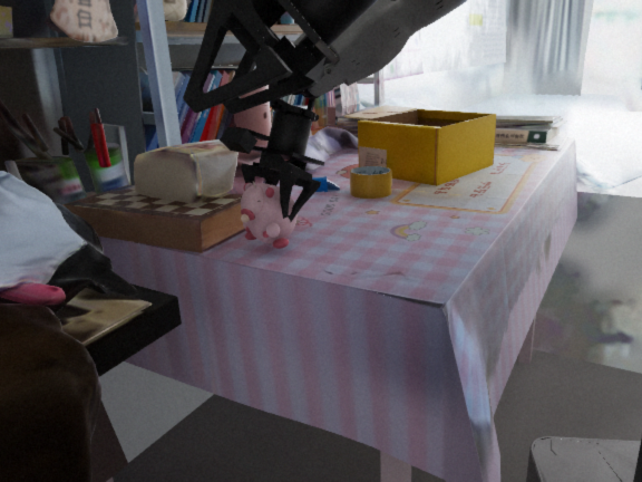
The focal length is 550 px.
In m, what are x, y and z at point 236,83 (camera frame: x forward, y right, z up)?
(0.381, -0.058, 0.109)

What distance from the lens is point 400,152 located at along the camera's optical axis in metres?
1.18

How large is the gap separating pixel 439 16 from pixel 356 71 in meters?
0.16

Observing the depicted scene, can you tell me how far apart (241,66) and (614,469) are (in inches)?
39.88

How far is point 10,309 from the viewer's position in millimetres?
558

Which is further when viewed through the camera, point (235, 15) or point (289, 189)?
point (289, 189)

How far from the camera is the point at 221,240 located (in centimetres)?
85.1

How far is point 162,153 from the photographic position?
35.54 inches

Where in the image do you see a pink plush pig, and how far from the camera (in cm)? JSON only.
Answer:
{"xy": [262, 203], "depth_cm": 76.8}

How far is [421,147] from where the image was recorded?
44.66 inches

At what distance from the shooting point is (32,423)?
471 millimetres

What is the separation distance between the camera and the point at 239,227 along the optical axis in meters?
0.89

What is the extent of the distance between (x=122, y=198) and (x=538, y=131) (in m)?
1.06

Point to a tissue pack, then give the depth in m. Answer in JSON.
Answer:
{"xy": [202, 162], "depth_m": 0.868}

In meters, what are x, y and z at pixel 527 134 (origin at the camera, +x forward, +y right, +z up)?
(1.461, 0.549, 0.283)

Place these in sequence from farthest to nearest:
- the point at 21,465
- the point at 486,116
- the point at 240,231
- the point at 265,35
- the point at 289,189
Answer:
the point at 486,116 → the point at 240,231 → the point at 289,189 → the point at 21,465 → the point at 265,35

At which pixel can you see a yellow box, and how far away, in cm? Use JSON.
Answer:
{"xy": [472, 137], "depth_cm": 119.7}

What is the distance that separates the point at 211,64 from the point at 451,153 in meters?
0.84

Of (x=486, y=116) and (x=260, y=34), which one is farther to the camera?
(x=486, y=116)

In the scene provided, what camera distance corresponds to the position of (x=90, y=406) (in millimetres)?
530

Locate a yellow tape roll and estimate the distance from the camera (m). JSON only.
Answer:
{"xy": [363, 177], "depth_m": 1.050}
